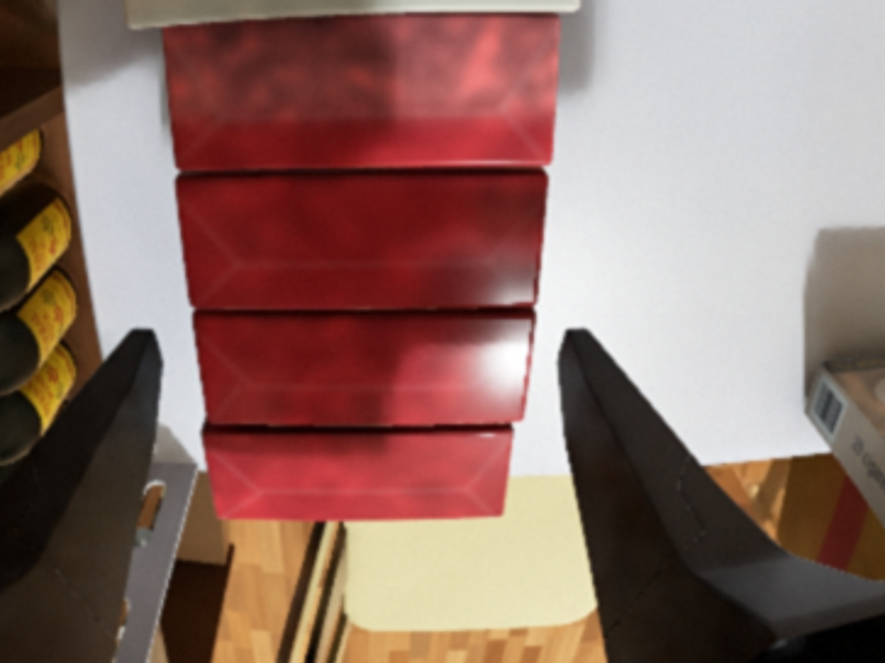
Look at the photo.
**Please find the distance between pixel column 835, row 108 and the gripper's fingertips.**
That's about 6.3 inches.

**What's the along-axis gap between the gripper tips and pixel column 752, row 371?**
Around 2.0 inches to go.

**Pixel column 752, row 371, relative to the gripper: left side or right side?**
I'd say right.

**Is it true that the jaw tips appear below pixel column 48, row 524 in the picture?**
No.

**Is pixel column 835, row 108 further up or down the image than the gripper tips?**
Pixel column 835, row 108 is further up in the image.

